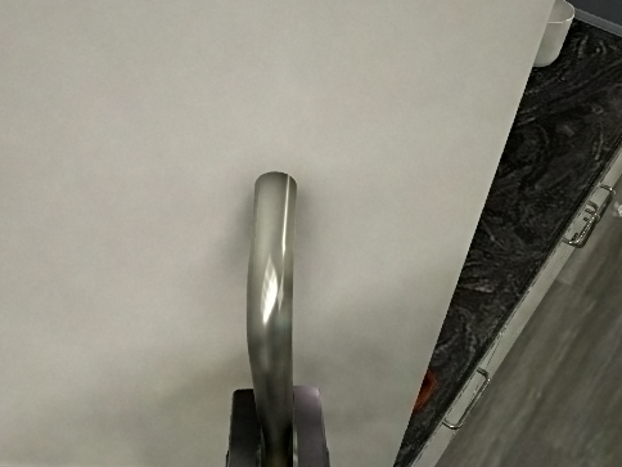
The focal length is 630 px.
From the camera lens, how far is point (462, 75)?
99 millimetres

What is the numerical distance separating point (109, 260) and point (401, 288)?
65 millimetres

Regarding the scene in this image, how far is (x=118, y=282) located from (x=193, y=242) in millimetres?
25

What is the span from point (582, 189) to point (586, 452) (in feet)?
3.038

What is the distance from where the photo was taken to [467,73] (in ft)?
0.324

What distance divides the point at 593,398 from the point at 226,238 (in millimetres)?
1804

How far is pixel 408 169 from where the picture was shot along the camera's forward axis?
114mm

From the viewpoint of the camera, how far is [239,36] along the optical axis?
0.308 feet

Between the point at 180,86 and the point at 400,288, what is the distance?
69mm

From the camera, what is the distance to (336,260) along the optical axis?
13.6 cm

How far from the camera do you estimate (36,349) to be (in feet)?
0.563

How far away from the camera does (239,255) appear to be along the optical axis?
135 mm

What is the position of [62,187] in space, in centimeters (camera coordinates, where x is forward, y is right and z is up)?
(11.9, -4.8, 0.9)

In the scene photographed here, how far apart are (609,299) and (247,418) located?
198.5 cm

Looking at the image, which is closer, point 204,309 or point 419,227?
point 419,227

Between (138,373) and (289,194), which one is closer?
(289,194)

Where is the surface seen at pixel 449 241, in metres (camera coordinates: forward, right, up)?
(0.130, 0.028, -0.002)

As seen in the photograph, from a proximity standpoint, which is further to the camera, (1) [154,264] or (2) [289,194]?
(1) [154,264]

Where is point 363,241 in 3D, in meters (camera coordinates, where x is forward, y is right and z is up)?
(0.131, 0.010, -0.002)

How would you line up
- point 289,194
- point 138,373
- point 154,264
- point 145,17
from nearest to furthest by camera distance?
point 145,17, point 289,194, point 154,264, point 138,373

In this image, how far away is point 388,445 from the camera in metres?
0.221

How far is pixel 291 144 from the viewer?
0.110 meters

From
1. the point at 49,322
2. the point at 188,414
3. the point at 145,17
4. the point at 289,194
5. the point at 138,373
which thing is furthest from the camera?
the point at 188,414
